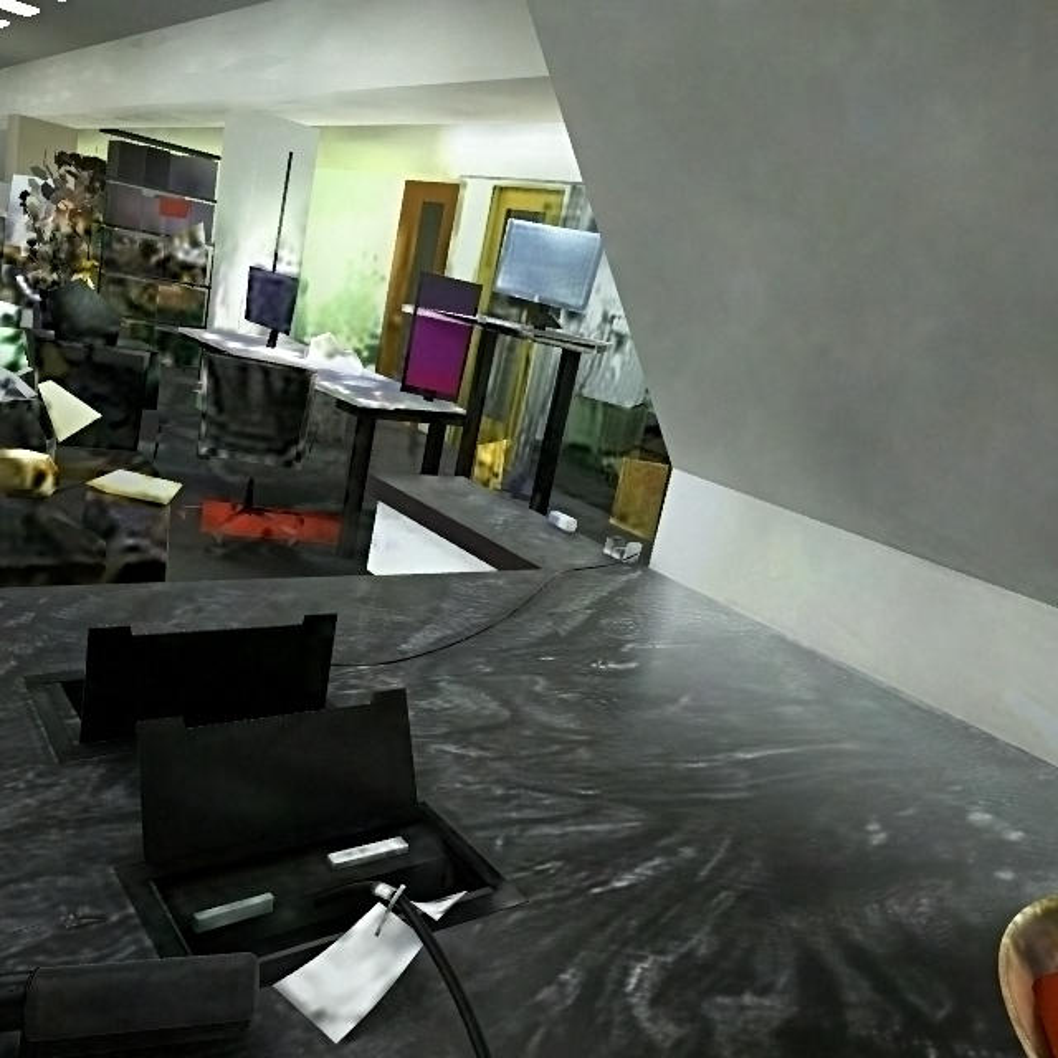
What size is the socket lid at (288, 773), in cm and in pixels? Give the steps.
Actual span ≈ 19.4 cm
Edges: (140, 793), (413, 758)
Span in pixels = sqrt((413 - 140)^2 + (793 - 758)^2) = 275 px
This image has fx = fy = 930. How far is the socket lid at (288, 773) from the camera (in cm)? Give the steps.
Depth = focal length * actual span / span in pixels = 930 * 19.4 / 275 = 65.6 cm
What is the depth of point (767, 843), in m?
0.74
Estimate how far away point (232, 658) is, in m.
0.74
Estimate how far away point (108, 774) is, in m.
0.65
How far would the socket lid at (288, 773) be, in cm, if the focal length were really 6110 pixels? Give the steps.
Depth = focal length * actual span / span in pixels = 6110 * 19.4 / 275 = 431.0 cm
